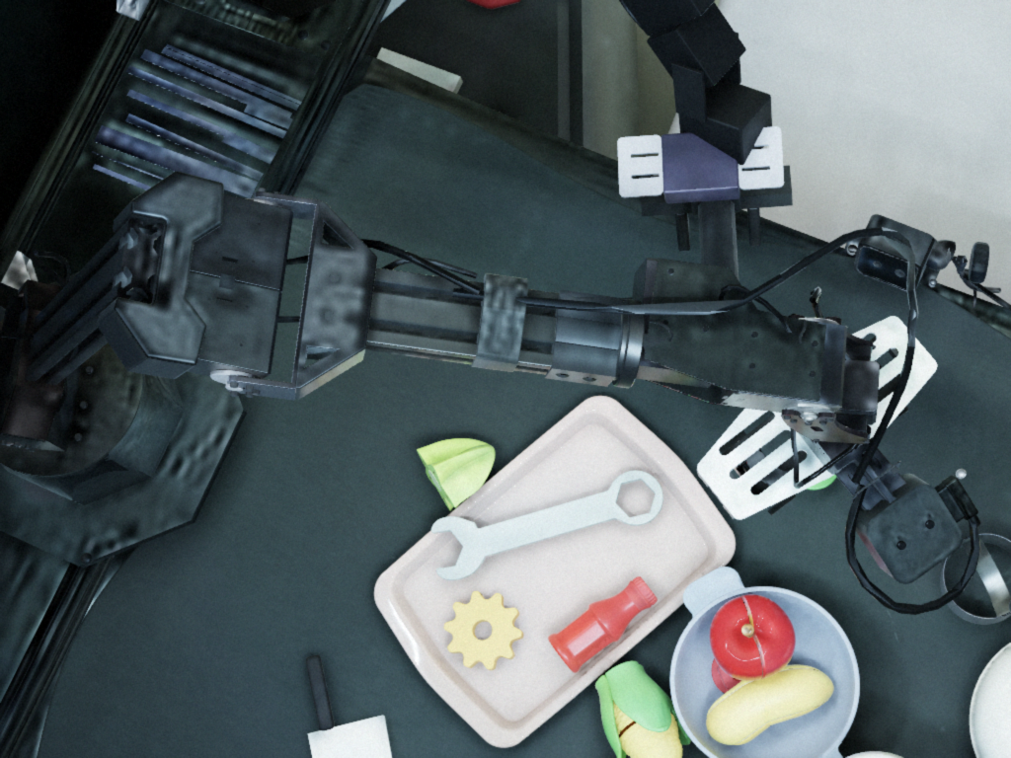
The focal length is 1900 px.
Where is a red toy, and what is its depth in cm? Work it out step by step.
Location: (603, 614)
Edge pixels: (559, 656), (649, 587)
Size in pixels = √((649 - 559)² + (656 - 587)²) = 113 px
Real size ≈ 7.5 cm
Depth = focal length × real size / size in pixels = 1900 × 7.5 / 113 = 126.1 cm
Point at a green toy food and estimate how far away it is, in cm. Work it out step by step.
Location: (475, 461)
Edge pixels: (431, 481), (488, 444)
Size in pixels = √((488 - 431)² + (481 - 444)²) = 68 px
Real size ≈ 4.7 cm
Depth = focal length × real size / size in pixels = 1900 × 4.7 / 68 = 131.3 cm
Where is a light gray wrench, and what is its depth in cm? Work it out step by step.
Location: (543, 528)
Edge pixels: (463, 545), (663, 495)
Size in pixels = √((663 - 463)² + (545 - 495)²) = 206 px
Real size ≈ 14.0 cm
Depth = focal length × real size / size in pixels = 1900 × 14.0 / 206 = 129.1 cm
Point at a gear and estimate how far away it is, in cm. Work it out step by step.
Location: (479, 603)
Edge pixels: (467, 667), (500, 594)
Size in pixels = √((500 - 467)² + (667 - 594)²) = 80 px
Real size ≈ 5.3 cm
Depth = focal length × real size / size in pixels = 1900 × 5.3 / 80 = 125.9 cm
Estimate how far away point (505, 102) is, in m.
1.558
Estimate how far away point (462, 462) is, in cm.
129.1
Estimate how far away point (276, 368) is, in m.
1.364
